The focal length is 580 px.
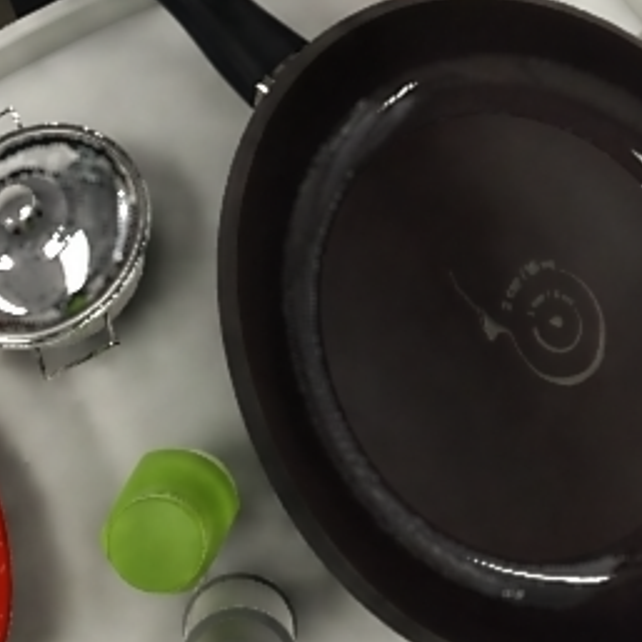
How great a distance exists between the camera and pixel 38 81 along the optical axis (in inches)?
10.59

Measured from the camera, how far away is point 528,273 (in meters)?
0.269

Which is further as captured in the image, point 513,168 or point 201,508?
point 513,168

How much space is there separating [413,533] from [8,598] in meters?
0.160

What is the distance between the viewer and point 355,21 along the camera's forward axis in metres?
0.233

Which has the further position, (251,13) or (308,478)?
(251,13)

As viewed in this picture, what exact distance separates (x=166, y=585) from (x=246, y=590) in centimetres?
9.8

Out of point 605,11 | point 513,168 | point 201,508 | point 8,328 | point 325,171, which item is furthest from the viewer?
point 605,11

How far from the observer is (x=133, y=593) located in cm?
21.2

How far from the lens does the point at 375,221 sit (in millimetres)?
266

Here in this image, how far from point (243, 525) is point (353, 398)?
0.231ft

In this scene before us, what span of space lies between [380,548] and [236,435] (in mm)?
75

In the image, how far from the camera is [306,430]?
0.227 meters

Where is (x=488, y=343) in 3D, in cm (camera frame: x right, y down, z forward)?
(7.6, 0.9, 25.7)

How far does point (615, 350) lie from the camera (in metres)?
0.266

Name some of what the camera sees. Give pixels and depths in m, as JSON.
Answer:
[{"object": "round metal cookware", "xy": [86, 198], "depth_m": 0.206}, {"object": "dark frying pan", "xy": [483, 385], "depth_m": 0.252}]

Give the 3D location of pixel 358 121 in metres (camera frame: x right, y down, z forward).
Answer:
(0.020, -0.096, 0.270)

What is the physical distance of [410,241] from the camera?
265mm
